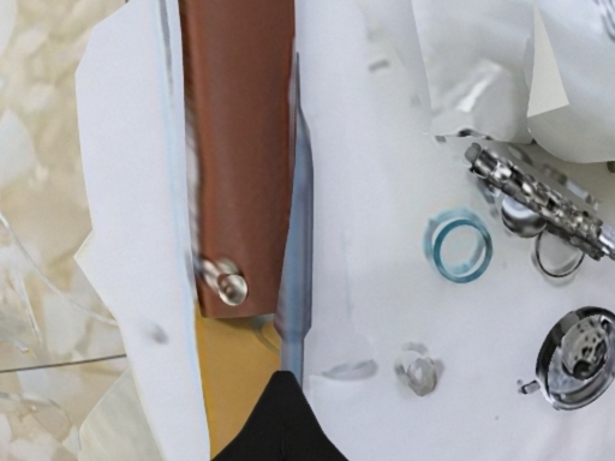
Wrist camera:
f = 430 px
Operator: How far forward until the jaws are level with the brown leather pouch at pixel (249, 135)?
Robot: approx. 0.019 meters
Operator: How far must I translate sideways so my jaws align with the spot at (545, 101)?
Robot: right by 0.062 meters
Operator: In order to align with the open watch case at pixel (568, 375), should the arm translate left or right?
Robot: right
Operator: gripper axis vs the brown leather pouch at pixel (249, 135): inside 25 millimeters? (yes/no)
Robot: no
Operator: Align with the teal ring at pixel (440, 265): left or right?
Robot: right
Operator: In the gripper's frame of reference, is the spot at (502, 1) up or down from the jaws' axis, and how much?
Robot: up by 0.096 meters
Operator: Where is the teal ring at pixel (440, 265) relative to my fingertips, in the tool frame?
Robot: right by 0.043 meters, up by 0.026 meters, forward by 0.018 meters
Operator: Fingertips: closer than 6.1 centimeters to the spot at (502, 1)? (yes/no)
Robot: no
